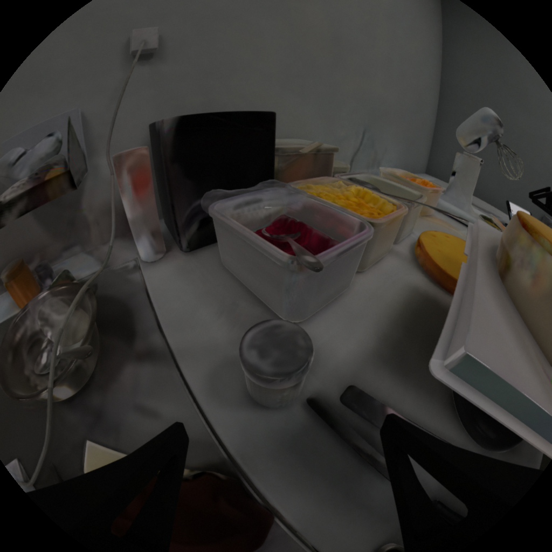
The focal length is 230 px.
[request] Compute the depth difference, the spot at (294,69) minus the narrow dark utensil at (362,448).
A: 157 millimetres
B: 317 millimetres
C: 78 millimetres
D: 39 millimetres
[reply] B
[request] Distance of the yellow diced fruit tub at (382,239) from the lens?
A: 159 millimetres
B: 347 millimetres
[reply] B
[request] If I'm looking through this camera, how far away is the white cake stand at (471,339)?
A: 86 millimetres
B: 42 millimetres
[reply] A
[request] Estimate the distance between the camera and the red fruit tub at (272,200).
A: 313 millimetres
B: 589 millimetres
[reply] A
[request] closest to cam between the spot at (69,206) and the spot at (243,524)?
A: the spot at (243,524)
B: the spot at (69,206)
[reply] A
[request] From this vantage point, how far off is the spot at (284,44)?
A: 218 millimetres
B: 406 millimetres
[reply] B
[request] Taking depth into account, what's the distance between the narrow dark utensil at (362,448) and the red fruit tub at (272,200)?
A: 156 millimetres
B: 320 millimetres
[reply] B
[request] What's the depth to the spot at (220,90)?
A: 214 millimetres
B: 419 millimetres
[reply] B
